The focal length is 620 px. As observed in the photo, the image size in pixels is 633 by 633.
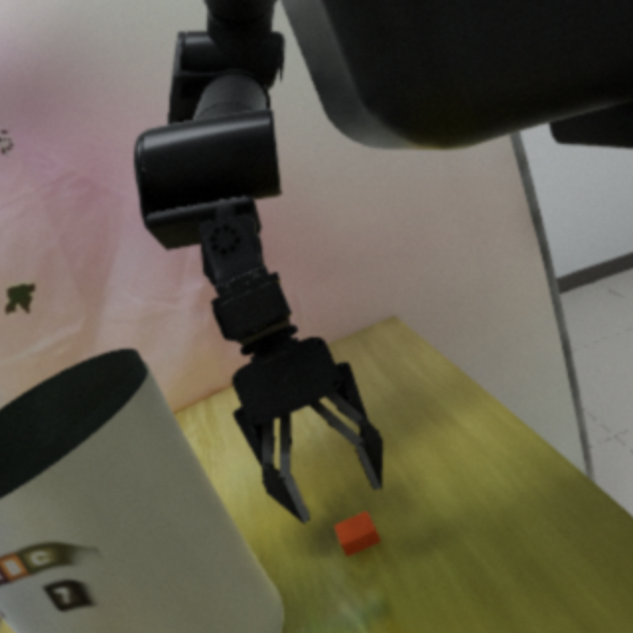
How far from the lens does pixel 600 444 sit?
5.277 feet

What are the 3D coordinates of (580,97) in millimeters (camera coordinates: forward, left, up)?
(219, -98, 90)

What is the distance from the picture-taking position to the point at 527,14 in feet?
0.639

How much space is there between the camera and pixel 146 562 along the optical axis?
0.335 meters

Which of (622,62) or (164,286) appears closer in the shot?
(622,62)

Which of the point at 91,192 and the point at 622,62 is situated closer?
the point at 622,62

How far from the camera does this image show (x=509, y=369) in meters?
1.023

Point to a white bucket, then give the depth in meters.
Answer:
[54,507], 0.307 meters

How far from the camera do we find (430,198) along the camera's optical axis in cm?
93.0

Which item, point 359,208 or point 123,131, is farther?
point 359,208

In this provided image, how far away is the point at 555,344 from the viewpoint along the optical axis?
1040 millimetres

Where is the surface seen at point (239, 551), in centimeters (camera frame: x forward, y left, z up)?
(40.9, 5.8, -16.1)

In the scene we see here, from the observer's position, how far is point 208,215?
480 mm

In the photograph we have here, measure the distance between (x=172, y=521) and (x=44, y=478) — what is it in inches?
3.44

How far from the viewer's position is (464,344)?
3.265 ft

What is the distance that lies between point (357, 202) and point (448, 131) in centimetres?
70.4

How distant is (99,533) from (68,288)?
1.942ft

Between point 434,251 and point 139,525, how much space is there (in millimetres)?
715
